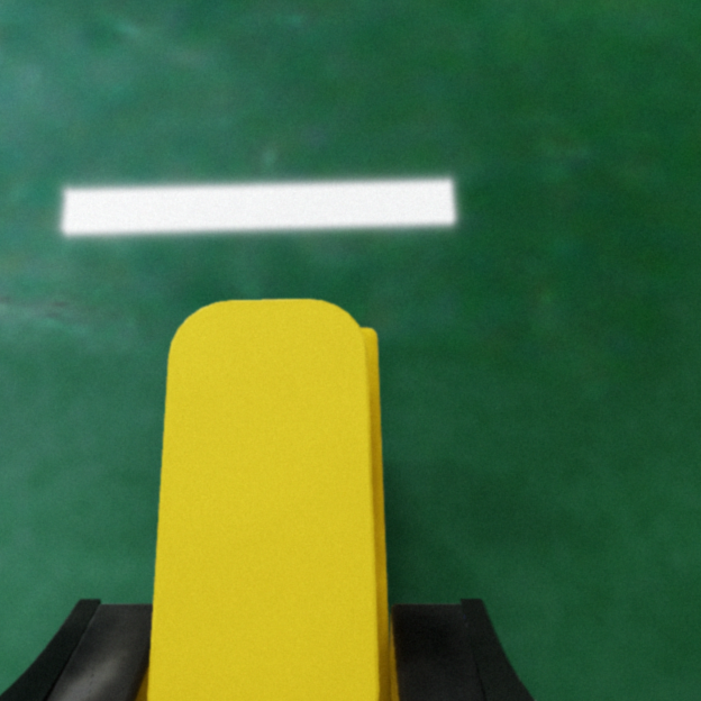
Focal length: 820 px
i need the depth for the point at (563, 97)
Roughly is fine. 0.21 metres.
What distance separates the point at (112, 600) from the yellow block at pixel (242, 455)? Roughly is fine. 0.08 metres.
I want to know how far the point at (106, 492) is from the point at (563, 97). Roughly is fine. 0.15 metres.
